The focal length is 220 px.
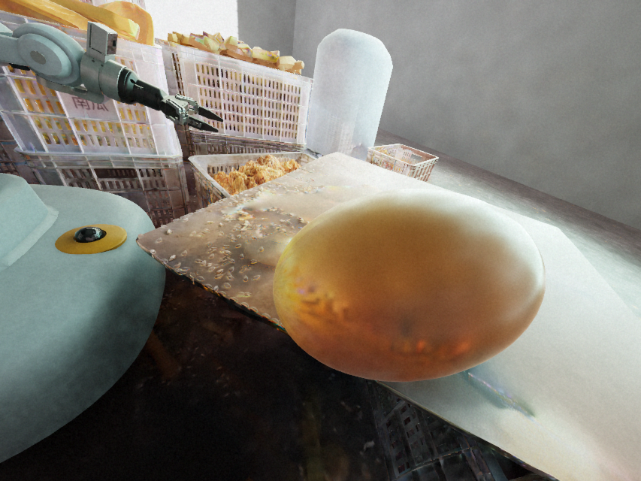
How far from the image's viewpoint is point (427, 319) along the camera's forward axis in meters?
0.175

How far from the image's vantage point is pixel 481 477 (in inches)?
9.72

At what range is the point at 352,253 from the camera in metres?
0.191

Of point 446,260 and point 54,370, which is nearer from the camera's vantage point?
point 446,260

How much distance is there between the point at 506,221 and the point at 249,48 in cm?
113.9

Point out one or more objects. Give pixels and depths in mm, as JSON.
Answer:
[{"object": "pumpkin", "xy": [458, 311], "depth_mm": 176}, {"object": "white crate", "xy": [17, 114], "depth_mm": 613}]

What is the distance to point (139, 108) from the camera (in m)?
0.695

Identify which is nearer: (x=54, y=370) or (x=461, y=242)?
(x=461, y=242)

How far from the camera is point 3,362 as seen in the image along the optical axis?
1.041 feet

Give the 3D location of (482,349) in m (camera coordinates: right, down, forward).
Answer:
(0.155, 0.103, 0.193)

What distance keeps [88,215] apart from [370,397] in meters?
0.739

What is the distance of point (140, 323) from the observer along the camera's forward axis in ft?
1.598

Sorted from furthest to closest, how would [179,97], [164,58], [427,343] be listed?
[164,58] → [179,97] → [427,343]

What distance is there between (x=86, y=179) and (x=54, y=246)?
16.12 inches

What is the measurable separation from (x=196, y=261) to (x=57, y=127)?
2.013 ft

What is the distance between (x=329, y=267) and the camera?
7.59 inches

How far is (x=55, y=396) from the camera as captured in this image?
366 millimetres

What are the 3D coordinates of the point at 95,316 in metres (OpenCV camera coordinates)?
(-0.344, 0.121, 0.390)
